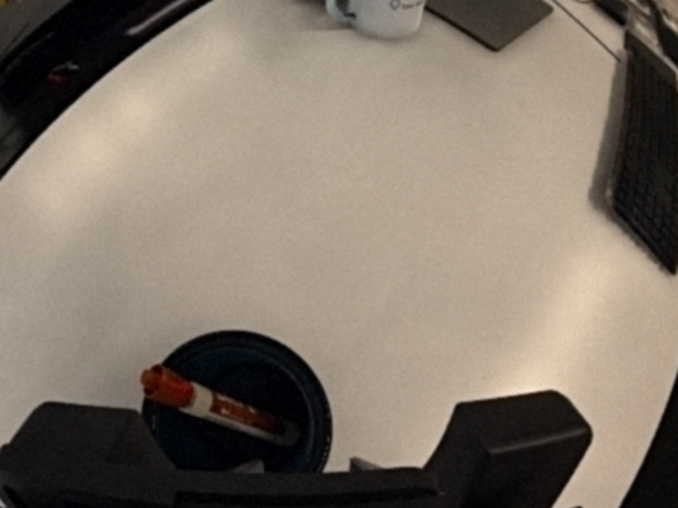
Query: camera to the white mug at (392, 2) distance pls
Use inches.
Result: It's 14.0 in away.
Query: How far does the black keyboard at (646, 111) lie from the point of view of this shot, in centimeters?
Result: 40.3 cm or so.
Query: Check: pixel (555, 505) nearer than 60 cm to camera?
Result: yes
